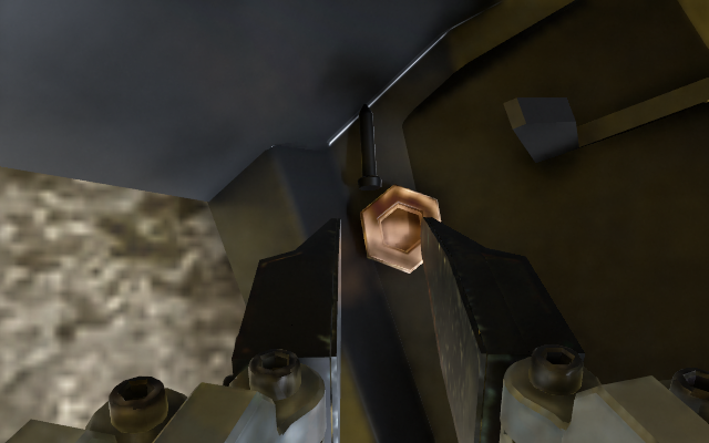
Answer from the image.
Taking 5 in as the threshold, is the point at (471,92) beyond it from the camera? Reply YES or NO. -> YES.
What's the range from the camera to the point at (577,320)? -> 18.7 cm.
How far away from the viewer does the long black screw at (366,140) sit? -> 19.6 cm.
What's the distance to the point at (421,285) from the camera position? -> 19.6 cm.
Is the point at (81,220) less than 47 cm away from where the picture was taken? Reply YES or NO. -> YES.
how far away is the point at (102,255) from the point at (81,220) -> 1.2 cm.
